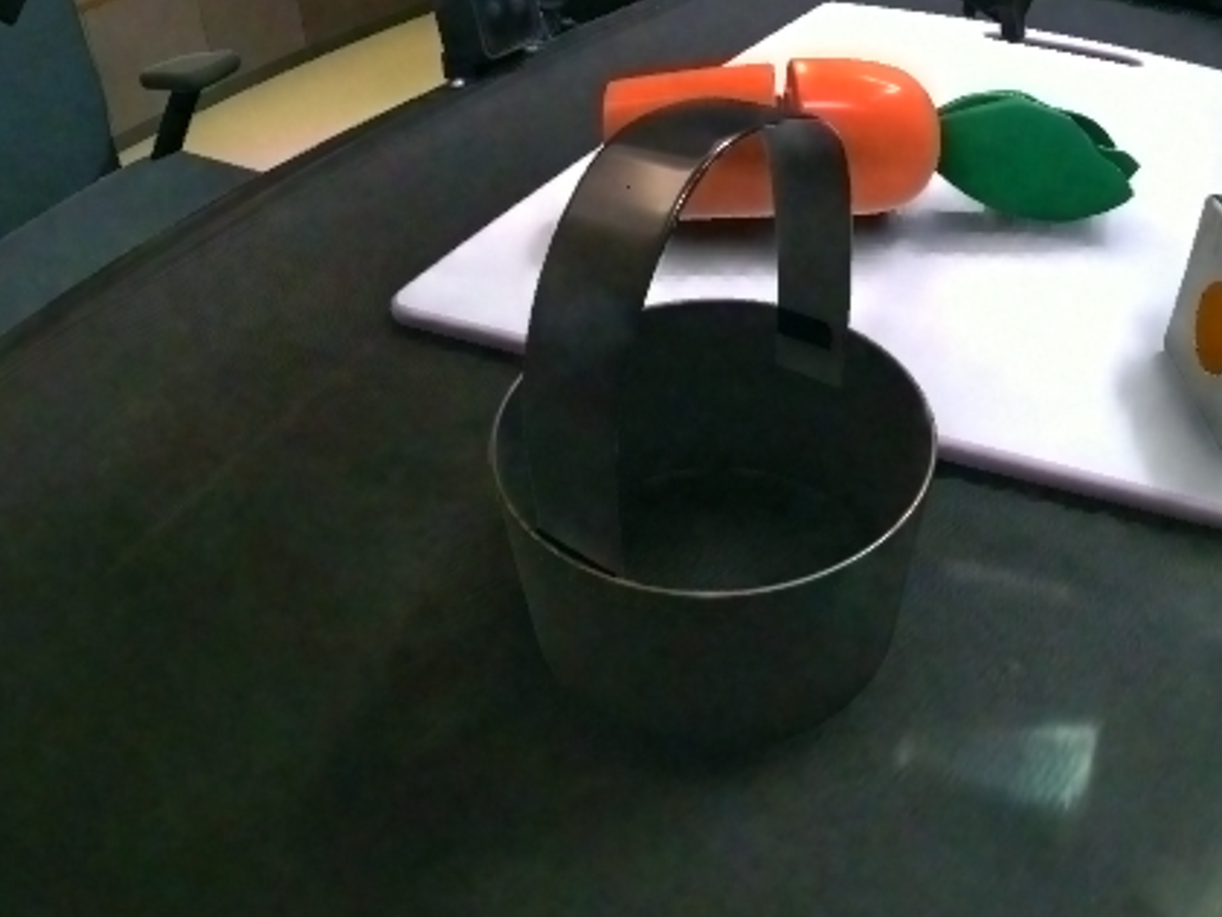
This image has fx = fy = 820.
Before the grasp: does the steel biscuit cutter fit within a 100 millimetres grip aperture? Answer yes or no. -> Yes.
